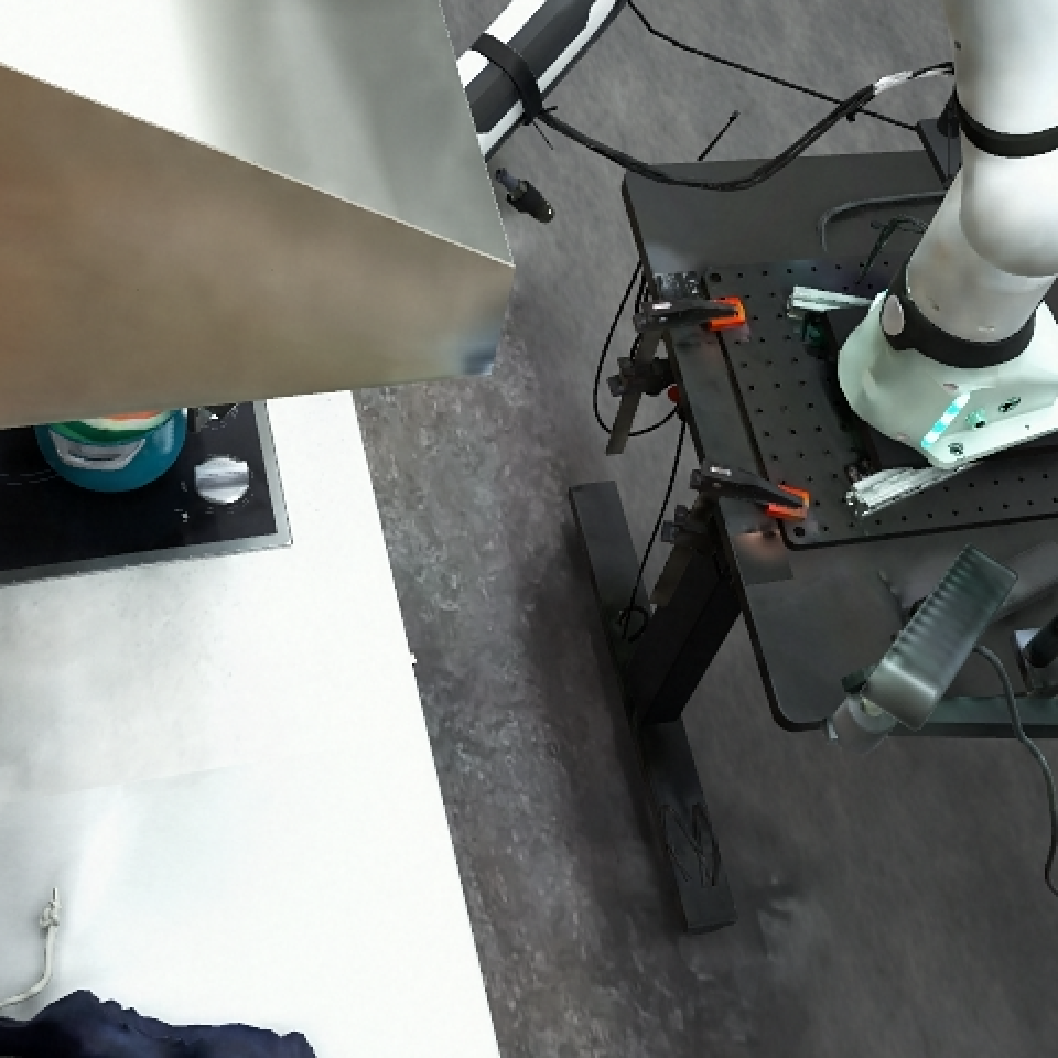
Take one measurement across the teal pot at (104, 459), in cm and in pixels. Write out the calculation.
Physical size ≈ 9.8 cm
Edges: (46, 461), (182, 446)
Apparent size = sqrt((182 - 46)^2 + (461 - 446)^2) = 137 px
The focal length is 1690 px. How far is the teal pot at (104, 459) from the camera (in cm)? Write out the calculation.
Depth = focal length * physical size / apparent size = 1690 * 9.8 / 137 = 120.9 cm
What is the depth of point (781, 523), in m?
1.50
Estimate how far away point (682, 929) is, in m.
2.09
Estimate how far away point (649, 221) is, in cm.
165.0
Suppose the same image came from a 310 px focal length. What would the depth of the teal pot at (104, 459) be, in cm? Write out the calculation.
Depth = focal length * physical size / apparent size = 310 * 9.8 / 137 = 22.2 cm
